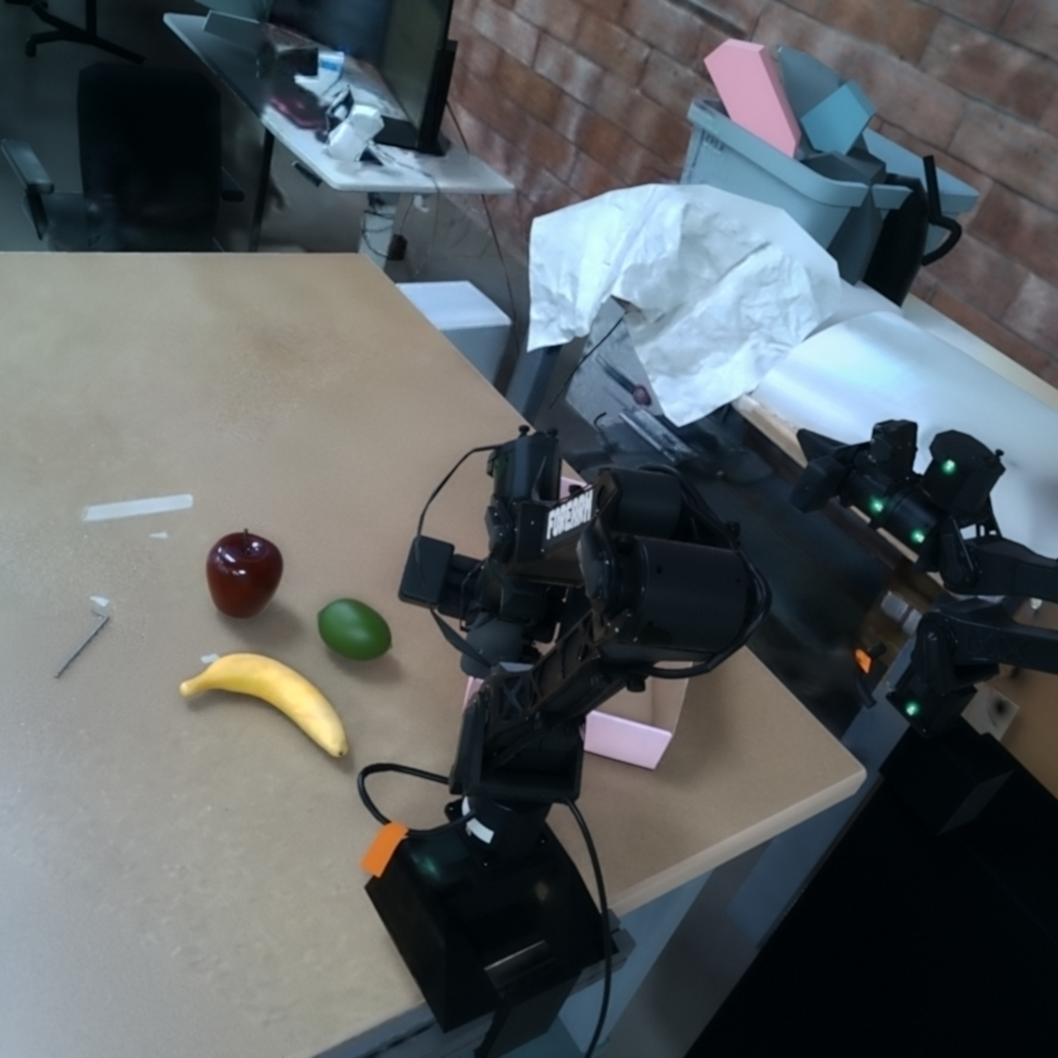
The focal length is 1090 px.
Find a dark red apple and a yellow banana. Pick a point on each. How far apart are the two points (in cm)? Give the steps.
Dark red apple: at (247, 567), depth ≈ 105.3 cm
Yellow banana: at (266, 686), depth ≈ 101.3 cm
Offset across the image ≈ 11.3 cm
Depth offset = 105.3 - 101.3 = 4.0 cm
Straight-line distance = √(offset across the image² + depth offset²) = √(11.3² + 4.0²) = 12.0 cm
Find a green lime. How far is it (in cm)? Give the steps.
Pixel: (355, 624)
Edge pixels: (327, 604), (380, 656)
Size in pixels = √((380 - 327)² + (656 - 604)²) = 74 px
Physical size ≈ 7.5 cm
Depth = focal length × physical size / size in pixels = 1090 × 7.5 / 74 = 110.5 cm
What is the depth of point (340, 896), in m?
0.890
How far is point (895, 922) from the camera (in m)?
1.295
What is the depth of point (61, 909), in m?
0.814
